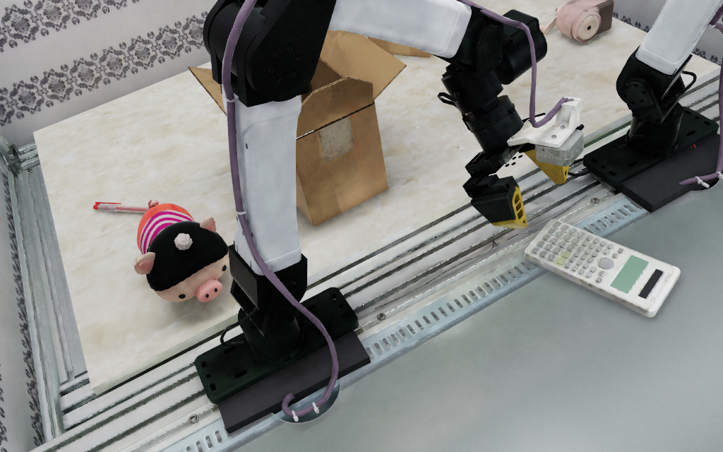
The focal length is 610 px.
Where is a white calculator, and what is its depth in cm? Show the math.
Position in the image: (647, 284)
Edges: (538, 233), (667, 294)
Apparent size = √((667 - 538)² + (294 - 233)²) = 143 px
Physical size ≈ 17.1 cm
Depth = focal length × physical size / apparent size = 610 × 17.1 / 143 = 72.9 cm
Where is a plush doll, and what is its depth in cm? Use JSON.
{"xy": [170, 251], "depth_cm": 76.8}
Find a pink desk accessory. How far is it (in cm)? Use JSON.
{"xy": [592, 23], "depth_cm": 112.2}
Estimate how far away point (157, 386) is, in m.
0.76
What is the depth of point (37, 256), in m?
1.00
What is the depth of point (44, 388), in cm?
84.5
